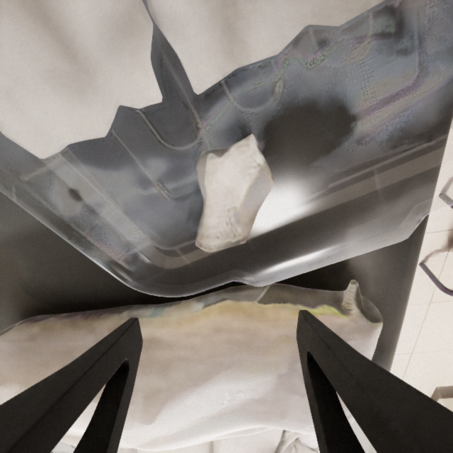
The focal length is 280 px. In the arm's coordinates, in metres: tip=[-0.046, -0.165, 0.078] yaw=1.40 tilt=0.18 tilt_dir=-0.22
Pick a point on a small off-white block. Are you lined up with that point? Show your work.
Small off-white block: at (232, 189)
Spot straight below the gripper: (223, 224)
Offset right in the picture ≈ 0.005 m
Offset up in the picture ≈ 0.023 m
Picture right, in the arm's axes = (cos(yaw), sin(yaw)) = (cos(1.40), sin(1.40)) = (0.170, 0.985)
Picture up, in the arm's axes = (-sin(yaw), cos(yaw)) = (-0.985, 0.170)
Move = offset right * picture right + offset up * picture up = 0.005 * (0.170, 0.985) + 0.023 * (-0.985, 0.170) = (-0.022, 0.009) m
Goal = tip + move = (-0.046, -0.165) + (-0.022, 0.009) = (-0.068, -0.156) m
Length of the move = sqrt((-0.022)^2 + 0.009^2) = 0.024 m
Lined up (within 0.02 m)? 0.024 >= 0.02, so no
